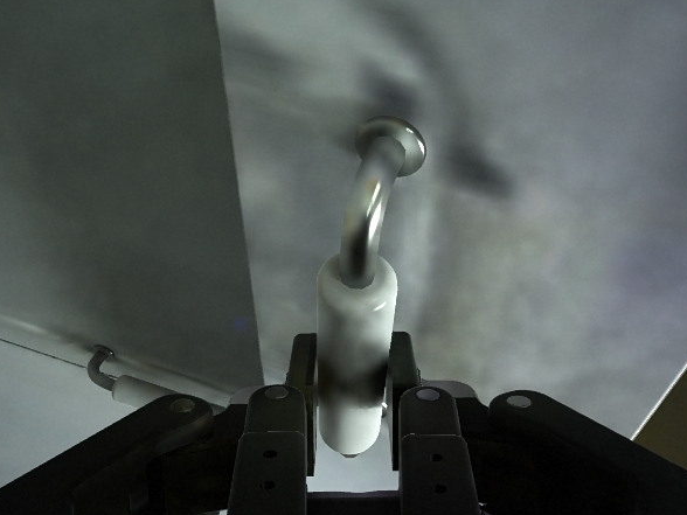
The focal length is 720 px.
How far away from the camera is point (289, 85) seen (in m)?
0.16

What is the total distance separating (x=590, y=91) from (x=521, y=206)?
3.3cm

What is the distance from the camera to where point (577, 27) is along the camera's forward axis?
0.408 ft

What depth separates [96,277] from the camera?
0.43m

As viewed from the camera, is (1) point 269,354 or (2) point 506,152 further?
(1) point 269,354

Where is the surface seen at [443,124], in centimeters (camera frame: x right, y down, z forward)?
(2.1, -2.8, 15.0)

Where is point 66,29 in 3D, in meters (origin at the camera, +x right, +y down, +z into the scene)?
(-0.110, -0.090, 0.286)

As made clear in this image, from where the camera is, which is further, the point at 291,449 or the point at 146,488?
the point at 146,488

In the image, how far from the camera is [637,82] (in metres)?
0.13

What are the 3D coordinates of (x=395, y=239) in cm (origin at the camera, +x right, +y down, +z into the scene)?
(1.3, -0.4, 18.2)

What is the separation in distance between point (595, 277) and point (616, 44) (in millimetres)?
61

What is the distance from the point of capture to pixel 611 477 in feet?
0.41

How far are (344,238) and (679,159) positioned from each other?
67 millimetres

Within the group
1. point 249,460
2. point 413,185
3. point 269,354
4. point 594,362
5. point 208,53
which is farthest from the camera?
point 208,53

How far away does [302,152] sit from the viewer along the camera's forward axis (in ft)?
0.56

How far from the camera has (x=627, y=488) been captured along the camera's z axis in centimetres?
12.1

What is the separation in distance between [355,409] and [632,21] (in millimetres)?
115

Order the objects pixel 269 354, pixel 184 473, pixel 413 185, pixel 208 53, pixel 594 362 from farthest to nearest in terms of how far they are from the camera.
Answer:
pixel 208 53 > pixel 269 354 > pixel 594 362 > pixel 413 185 > pixel 184 473

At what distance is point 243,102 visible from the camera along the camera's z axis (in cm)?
16.4

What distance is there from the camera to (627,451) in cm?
12.8

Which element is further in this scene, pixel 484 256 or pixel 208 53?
pixel 208 53

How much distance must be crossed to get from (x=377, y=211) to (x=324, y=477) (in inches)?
7.76

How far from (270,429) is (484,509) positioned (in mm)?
42
